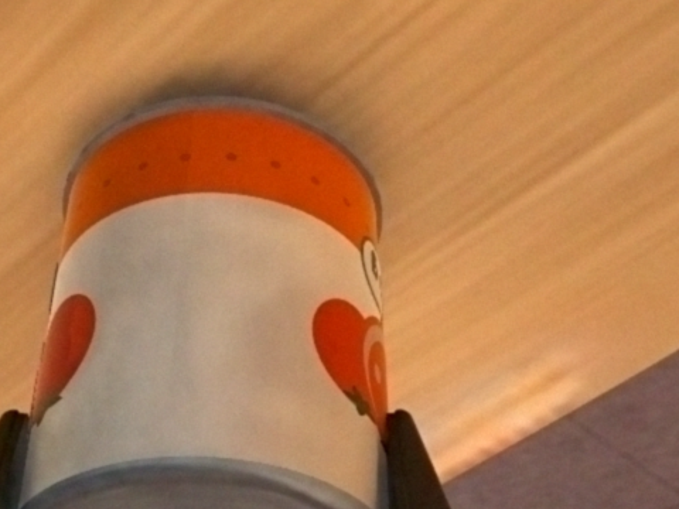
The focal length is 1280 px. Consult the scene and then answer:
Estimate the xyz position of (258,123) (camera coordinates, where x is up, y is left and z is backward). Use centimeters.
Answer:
(1.7, 1.1, -16.8)

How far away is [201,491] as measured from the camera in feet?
0.44

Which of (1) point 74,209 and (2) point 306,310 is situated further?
(1) point 74,209

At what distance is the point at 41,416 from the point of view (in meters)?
0.15

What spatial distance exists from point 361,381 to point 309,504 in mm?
21

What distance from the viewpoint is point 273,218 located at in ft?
0.52

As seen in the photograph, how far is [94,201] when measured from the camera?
0.17 m

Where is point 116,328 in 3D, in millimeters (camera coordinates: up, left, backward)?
(-9, 26, -147)

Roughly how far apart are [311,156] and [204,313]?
0.107 ft

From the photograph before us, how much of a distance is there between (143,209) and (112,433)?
0.109 ft

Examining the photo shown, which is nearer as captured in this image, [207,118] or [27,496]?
[27,496]

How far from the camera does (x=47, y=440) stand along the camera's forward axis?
0.471 feet

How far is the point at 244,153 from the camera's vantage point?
0.538 feet

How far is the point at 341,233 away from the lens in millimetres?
165

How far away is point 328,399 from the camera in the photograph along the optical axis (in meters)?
0.14

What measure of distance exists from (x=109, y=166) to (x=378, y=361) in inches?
1.73

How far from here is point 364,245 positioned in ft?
0.55

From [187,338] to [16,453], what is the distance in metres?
0.03

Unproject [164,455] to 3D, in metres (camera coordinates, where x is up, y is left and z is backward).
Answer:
(-0.021, 0.018, -0.133)
